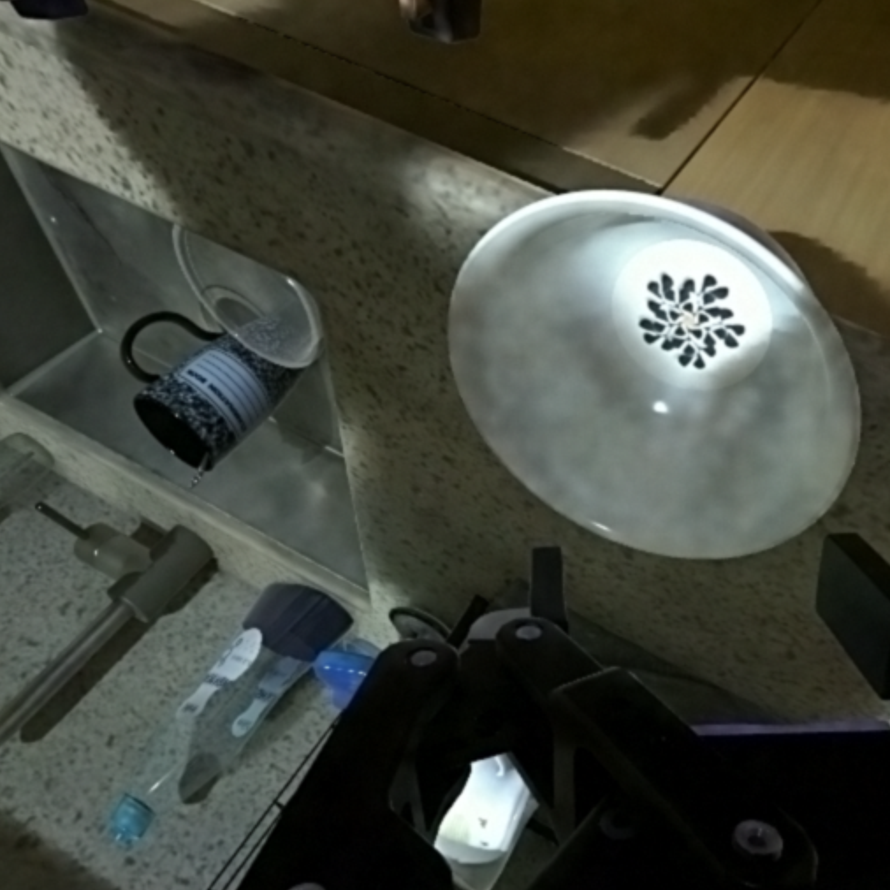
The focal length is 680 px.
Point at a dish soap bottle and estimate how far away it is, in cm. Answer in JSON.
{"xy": [306, 614], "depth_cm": 69.8}
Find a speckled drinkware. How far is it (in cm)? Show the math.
Position in the image: (250, 387)
Opposite edges: (174, 455), (223, 332)
Apparent span = √((223 − 174)² + (455 − 332)²) = 132 px
Physical span ≈ 12.6 cm
Depth = focal length × physical span / apparent span = 680 × 12.6 / 132 = 64.9 cm
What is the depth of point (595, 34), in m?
0.437
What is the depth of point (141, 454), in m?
0.773
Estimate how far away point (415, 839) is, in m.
0.080
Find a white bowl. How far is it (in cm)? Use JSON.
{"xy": [656, 310], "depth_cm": 27.2}
